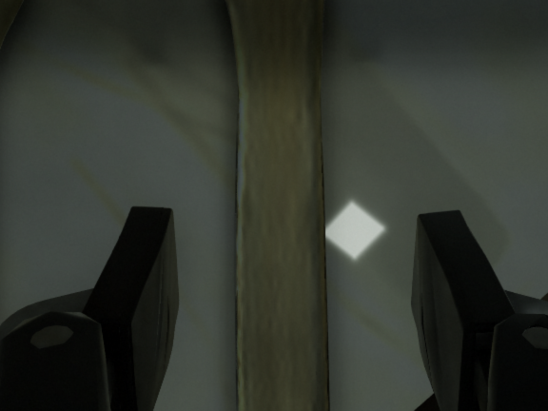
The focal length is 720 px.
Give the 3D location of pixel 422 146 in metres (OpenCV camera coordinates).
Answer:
(0.038, -0.015, 0.183)

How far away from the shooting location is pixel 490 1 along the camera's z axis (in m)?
0.168

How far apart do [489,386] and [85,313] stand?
51mm

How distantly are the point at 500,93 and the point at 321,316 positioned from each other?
7.5 cm

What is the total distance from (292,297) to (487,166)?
0.062 m

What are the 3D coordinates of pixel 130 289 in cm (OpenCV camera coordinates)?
(-2.0, 1.2, 10.0)

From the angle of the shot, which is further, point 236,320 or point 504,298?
point 236,320

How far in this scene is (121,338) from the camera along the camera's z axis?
0.308 feet

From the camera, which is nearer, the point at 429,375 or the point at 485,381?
the point at 485,381

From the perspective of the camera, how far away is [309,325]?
0.649 ft

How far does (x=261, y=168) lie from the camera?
0.180 m

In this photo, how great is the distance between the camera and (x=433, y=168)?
18.6 cm

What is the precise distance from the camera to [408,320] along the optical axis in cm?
20.5

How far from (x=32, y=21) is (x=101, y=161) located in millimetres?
37

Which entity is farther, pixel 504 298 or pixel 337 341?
pixel 337 341

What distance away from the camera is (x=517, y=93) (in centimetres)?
17.7

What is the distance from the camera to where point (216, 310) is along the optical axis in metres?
0.204

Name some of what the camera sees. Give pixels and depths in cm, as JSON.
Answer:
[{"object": "wooden spatula", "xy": [291, 350], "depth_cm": 20.1}]
